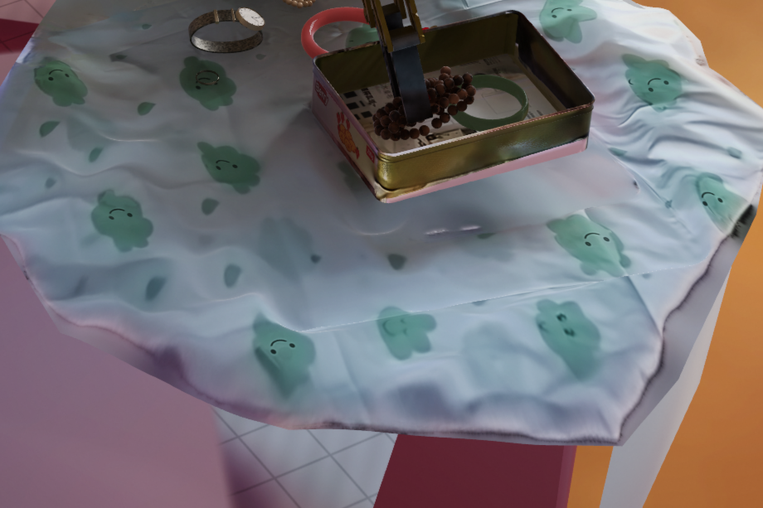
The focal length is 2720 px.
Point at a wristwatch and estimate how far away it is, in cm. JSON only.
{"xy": [252, 20], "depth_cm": 235.1}
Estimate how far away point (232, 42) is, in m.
2.372
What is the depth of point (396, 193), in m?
2.221
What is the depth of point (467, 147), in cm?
223.2
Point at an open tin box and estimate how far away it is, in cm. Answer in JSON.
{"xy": [352, 67], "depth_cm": 232.1}
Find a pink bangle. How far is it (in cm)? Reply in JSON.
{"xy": [328, 17], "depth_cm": 240.4}
